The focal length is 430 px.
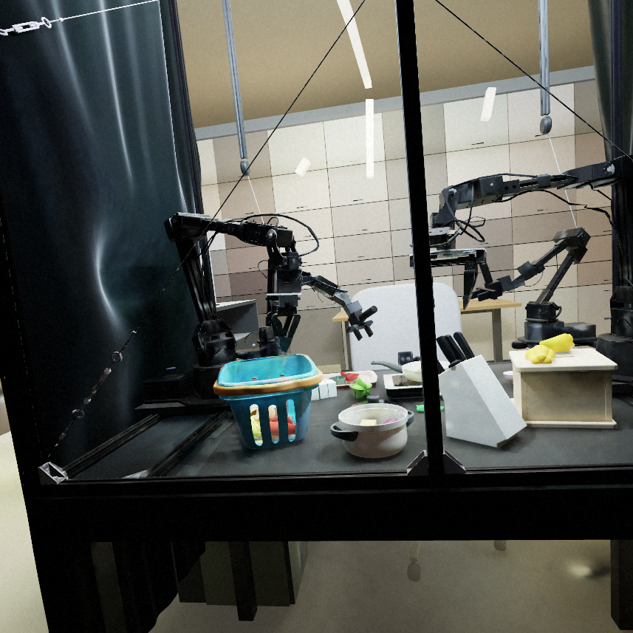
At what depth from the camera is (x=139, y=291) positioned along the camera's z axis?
1133 mm

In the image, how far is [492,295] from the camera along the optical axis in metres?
1.332

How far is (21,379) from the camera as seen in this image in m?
0.641

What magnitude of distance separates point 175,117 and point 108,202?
548mm

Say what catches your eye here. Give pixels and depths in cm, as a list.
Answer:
- beige wooden box [557, 394]: 71.9 cm
- pot [368, 443]: 66.0 cm
- teal basket [245, 389]: 70.0 cm

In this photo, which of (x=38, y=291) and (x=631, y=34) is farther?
(x=631, y=34)

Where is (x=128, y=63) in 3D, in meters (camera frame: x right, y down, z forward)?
(-0.463, -0.619, 1.088)

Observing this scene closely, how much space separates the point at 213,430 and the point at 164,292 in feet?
1.552

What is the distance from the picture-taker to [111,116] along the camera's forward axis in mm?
983

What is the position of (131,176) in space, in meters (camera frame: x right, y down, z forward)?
(-0.445, -0.335, 1.054)

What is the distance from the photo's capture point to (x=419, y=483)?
569mm

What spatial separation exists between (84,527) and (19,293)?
14.69 inches

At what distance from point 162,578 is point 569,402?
1031mm

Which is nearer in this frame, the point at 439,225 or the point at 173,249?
the point at 439,225

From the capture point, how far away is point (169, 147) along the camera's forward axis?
1228mm

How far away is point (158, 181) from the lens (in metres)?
1.164

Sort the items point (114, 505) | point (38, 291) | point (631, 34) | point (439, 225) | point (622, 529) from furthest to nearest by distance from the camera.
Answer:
point (631, 34)
point (439, 225)
point (38, 291)
point (114, 505)
point (622, 529)

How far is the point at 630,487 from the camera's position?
20.40 inches
